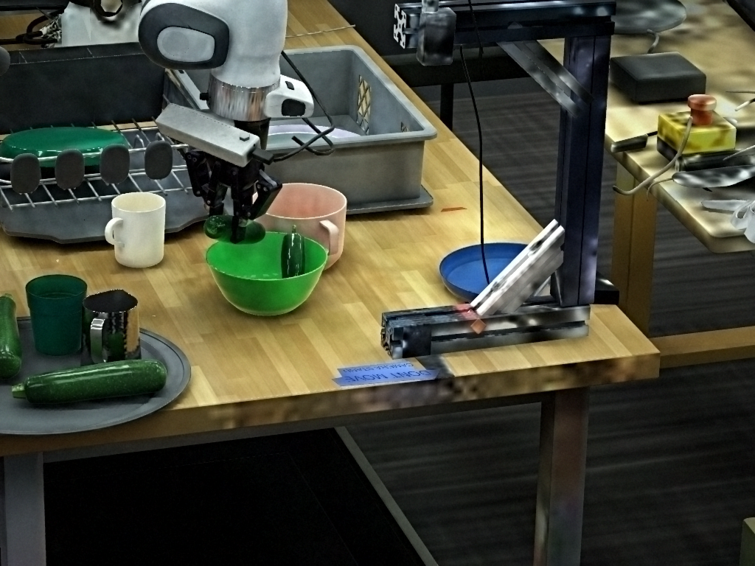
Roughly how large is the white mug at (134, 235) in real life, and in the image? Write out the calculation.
Actual size ≈ 10.4 cm
Endpoints: (133, 267), (136, 192)
Size in the image = √((136 − 133)² + (267 − 192)²) = 75 px
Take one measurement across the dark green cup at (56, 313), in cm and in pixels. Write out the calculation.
Actual size ≈ 10.5 cm
Endpoints: (56, 274), (56, 355)
Size in the image = 355 − 274 = 81 px
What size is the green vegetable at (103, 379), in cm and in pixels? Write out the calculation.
Actual size ≈ 18.3 cm
Endpoints: (11, 390), (166, 373)
Size in the image = √((166 − 11)² + (390 − 373)²) = 156 px
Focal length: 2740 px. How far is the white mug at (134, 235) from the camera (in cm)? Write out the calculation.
Distance = focal length × actual size ÷ size in the image = 2740 × 10.4 ÷ 75 = 379.9 cm
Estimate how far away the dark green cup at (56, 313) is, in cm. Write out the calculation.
Distance = focal length × actual size ÷ size in the image = 2740 × 10.5 ÷ 81 = 355.2 cm
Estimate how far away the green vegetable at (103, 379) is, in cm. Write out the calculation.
Distance = focal length × actual size ÷ size in the image = 2740 × 18.3 ÷ 156 = 321.4 cm
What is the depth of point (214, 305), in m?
3.52
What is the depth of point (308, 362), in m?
3.37
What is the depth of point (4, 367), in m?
3.28
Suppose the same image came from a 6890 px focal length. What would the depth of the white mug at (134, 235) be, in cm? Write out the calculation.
Distance = focal length × actual size ÷ size in the image = 6890 × 10.4 ÷ 75 = 955.4 cm
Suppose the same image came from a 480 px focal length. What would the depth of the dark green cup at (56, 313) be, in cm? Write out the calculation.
Distance = focal length × actual size ÷ size in the image = 480 × 10.5 ÷ 81 = 62.2 cm
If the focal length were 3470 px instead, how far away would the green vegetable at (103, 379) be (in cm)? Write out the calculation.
Distance = focal length × actual size ÷ size in the image = 3470 × 18.3 ÷ 156 = 407.1 cm
